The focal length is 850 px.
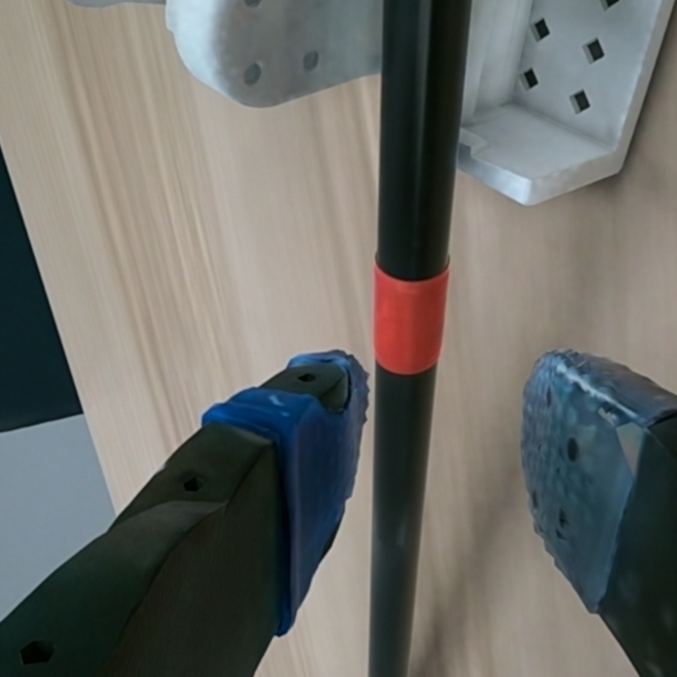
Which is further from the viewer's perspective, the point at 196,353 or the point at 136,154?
the point at 196,353

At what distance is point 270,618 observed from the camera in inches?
3.92

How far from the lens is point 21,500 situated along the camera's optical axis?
2.840 feet

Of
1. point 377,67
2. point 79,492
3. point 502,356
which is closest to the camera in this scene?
point 377,67

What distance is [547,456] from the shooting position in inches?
4.19

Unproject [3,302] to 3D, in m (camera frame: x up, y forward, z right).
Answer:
(0.017, 0.411, -0.160)

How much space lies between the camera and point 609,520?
9.6cm

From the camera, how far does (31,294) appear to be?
41.5 centimetres

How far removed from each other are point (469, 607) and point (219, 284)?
114 millimetres

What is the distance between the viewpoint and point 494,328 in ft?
0.57

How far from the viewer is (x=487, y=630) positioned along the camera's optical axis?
21.5 cm

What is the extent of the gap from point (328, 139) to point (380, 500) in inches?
3.14

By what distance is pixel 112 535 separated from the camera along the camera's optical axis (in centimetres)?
6.9

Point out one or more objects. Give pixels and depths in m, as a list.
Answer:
- black rod (424, 140): 0.115 m

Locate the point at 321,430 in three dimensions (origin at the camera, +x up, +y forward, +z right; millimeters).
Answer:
(-10, 96, -2)

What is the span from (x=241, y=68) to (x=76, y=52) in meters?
0.18

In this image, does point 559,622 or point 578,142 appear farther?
point 559,622

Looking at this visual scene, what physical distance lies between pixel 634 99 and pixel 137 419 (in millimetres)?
259
